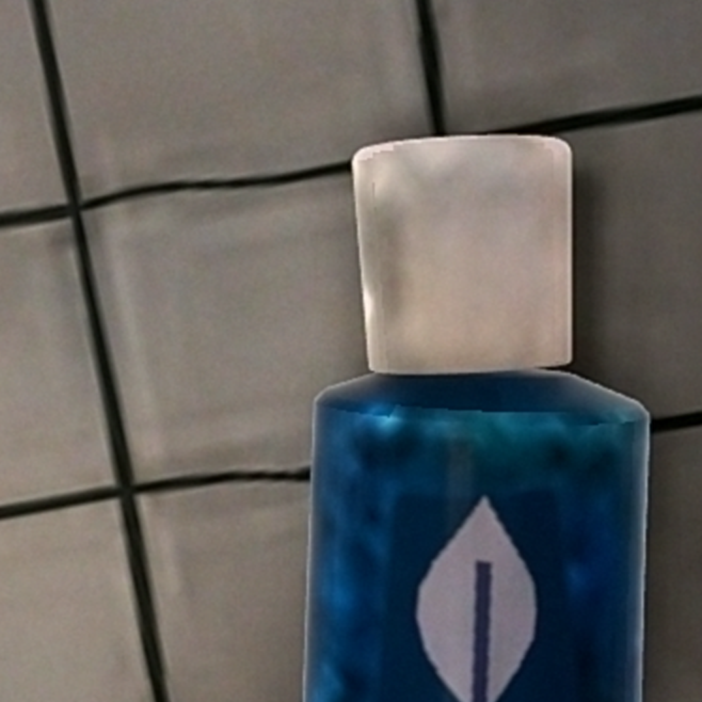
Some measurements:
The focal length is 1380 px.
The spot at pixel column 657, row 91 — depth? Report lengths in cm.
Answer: 17.2 cm
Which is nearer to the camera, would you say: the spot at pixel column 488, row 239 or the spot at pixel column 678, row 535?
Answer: the spot at pixel column 488, row 239
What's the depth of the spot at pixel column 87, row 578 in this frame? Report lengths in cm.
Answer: 18.4 cm
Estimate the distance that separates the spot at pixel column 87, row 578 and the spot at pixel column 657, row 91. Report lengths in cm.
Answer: 9.7 cm
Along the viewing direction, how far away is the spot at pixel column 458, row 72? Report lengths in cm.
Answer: 17.4 cm
